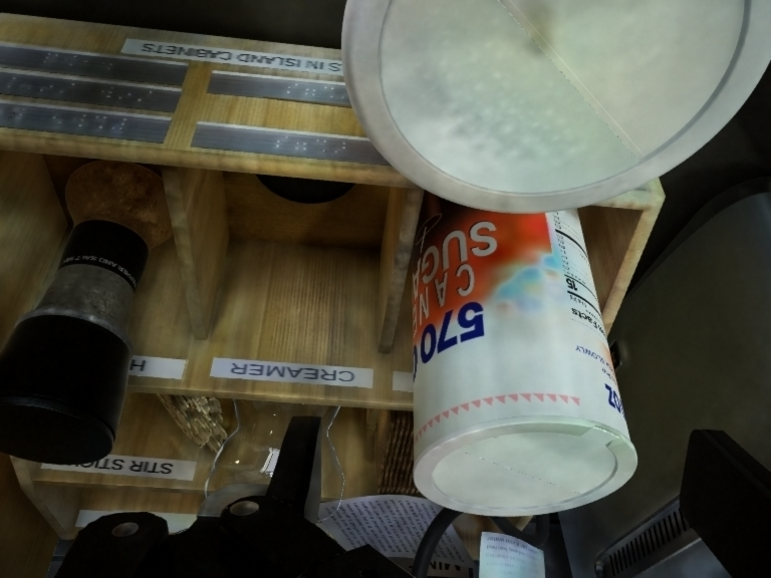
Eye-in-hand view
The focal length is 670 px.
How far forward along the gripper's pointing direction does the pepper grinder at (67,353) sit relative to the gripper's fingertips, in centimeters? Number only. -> 11.7
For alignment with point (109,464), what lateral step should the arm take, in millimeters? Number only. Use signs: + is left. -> +184
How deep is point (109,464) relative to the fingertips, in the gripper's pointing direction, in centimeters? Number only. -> 20.3
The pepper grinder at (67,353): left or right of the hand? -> left
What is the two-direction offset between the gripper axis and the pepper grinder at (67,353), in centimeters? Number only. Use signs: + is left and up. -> [+15.9, -1.6]
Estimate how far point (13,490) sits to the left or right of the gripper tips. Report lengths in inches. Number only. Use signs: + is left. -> +9.5
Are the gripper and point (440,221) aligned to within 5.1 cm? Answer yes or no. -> Yes.
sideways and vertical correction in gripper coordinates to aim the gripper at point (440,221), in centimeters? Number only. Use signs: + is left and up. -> [+0.2, +3.9]
